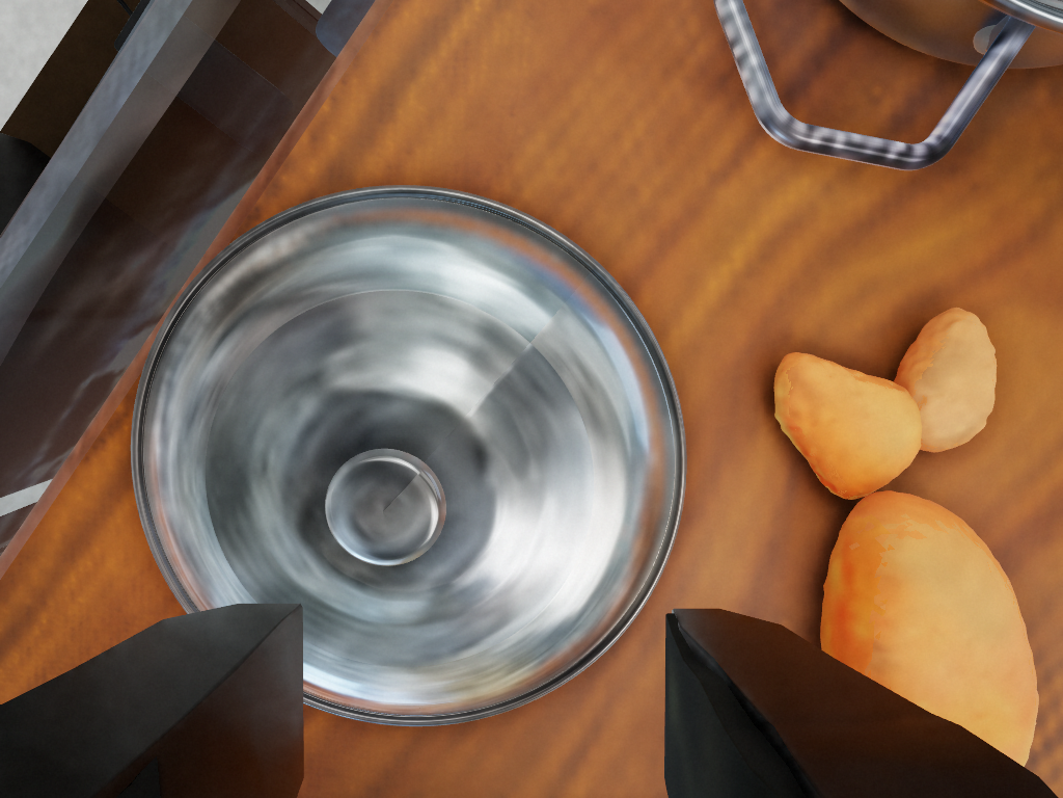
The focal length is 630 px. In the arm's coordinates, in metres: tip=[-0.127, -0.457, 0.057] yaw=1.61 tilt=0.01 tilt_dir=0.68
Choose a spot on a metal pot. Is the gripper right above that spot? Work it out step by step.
Metal pot: at (952, 31)
Spot straight below the gripper: (494, 597)
Offset right in the image ≈ 0.066 m
Offset up in the image ≈ 0.084 m
Image right, in the arm's axes = (cos(yaw), sin(yaw)) = (cos(1.61), sin(1.61)) = (-0.039, 0.999)
Image up, in the arm's axes = (-sin(yaw), cos(yaw)) = (-0.999, -0.039)
Move = offset right × image right + offset up × image up = 0.066 × (-0.039, 0.999) + 0.084 × (-0.999, -0.039) = (-0.086, 0.063) m
Goal = tip + move = (-0.127, -0.457) + (-0.086, 0.063) = (-0.213, -0.394) m
Distance to move = √((-0.086)² + 0.063²) = 0.107 m
Lined up (within 0.02 m)? 0.107 ≥ 0.02, so no
